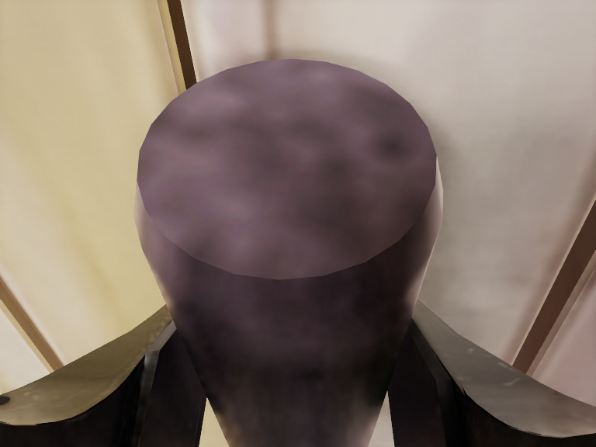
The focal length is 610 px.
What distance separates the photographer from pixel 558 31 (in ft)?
0.297

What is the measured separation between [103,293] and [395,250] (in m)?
0.129

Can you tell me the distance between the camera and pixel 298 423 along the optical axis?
10.7 cm

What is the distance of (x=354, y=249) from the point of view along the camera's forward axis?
0.241 feet

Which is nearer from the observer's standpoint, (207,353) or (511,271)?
(207,353)

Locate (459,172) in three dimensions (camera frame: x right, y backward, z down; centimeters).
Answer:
(3.1, -11.6, -1.0)

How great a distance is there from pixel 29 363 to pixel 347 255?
0.672 ft

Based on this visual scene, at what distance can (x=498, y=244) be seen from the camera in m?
0.129

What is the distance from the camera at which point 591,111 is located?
100 mm

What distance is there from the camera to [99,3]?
0.103m

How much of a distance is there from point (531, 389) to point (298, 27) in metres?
0.066

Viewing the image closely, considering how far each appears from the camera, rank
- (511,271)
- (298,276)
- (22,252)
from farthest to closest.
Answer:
1. (22,252)
2. (511,271)
3. (298,276)

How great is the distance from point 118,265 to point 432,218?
4.37 inches

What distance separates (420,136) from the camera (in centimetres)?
8.5

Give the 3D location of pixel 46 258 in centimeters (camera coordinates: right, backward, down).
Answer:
(-7.1, -17.3, 1.0)

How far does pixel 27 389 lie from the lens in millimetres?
84

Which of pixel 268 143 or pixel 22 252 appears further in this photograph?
pixel 22 252

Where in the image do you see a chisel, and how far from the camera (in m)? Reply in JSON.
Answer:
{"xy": [310, 305], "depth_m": 0.074}
